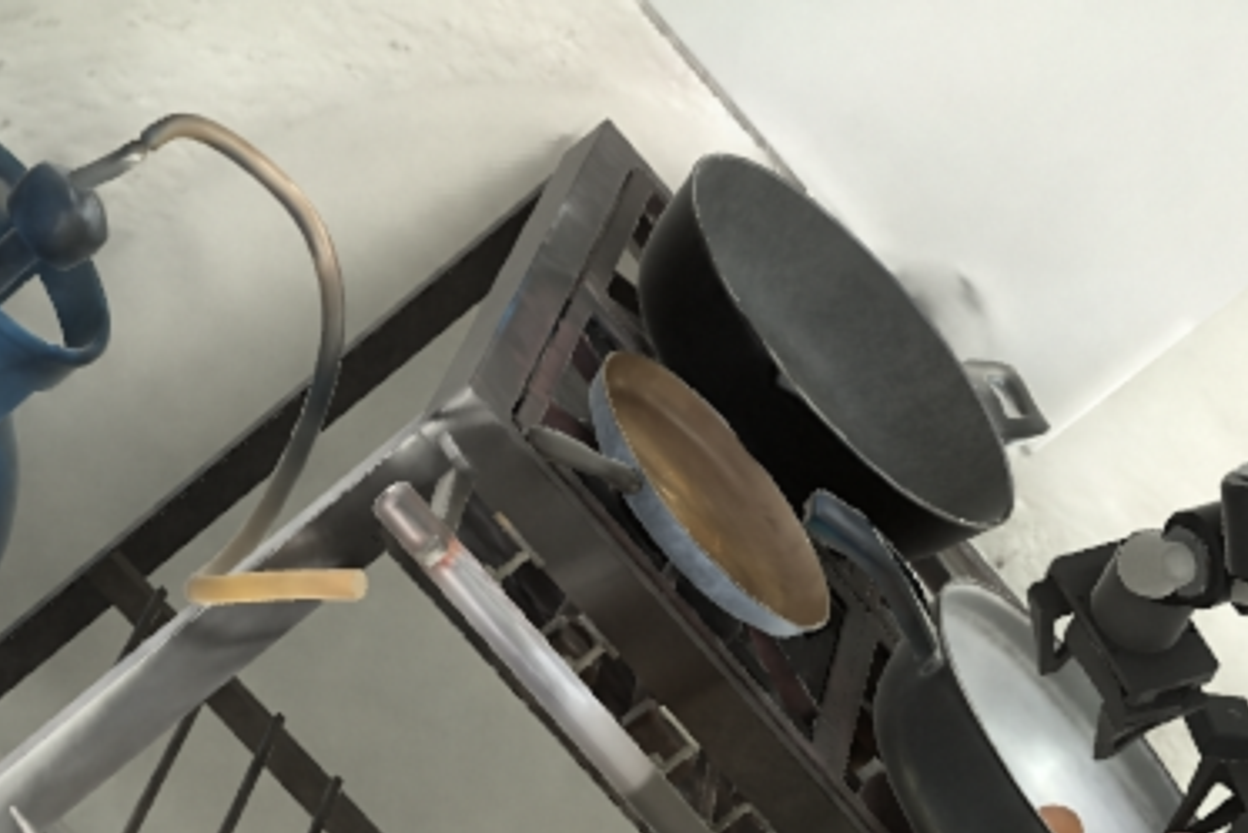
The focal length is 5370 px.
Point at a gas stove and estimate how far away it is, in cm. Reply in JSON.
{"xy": [590, 172], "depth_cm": 377.1}
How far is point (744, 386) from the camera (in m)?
3.54
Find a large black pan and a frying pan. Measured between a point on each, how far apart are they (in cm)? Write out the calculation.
Large black pan: pixel (895, 403), depth ≈ 381.6 cm
Frying pan: pixel (734, 520), depth ≈ 353.7 cm
Gap across the image ≈ 14.2 cm
Depth gap = 381.6 - 353.7 = 27.9 cm
Total distance = sqrt(gap across the image^2 + depth gap^2) = sqrt(14.2^2 + 27.9^2) = 31.3 cm
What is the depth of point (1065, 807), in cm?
356.0
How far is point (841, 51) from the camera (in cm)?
387.8
